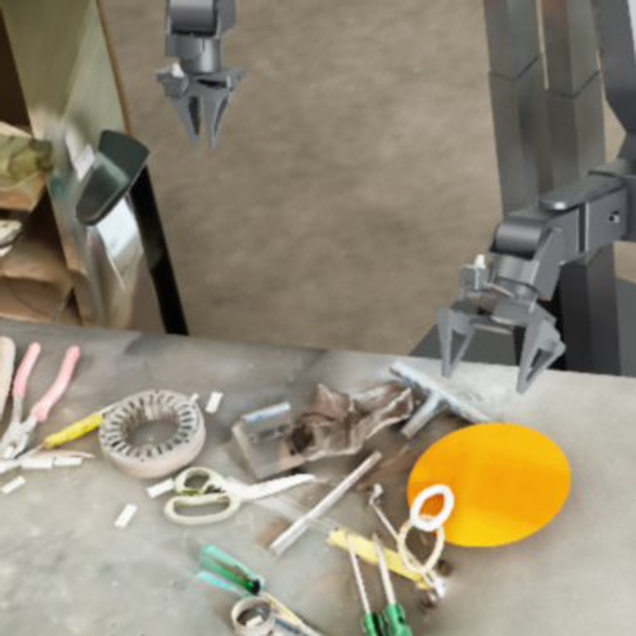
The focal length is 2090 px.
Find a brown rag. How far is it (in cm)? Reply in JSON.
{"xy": [331, 425], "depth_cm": 259.8}
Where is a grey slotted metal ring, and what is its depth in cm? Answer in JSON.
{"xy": [118, 427], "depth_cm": 263.6}
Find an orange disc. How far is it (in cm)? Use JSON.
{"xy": [533, 473], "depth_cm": 252.9}
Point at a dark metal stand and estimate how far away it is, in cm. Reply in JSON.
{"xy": [258, 446], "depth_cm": 260.7}
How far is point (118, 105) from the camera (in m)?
3.500
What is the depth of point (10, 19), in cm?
310.5
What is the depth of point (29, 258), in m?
3.652
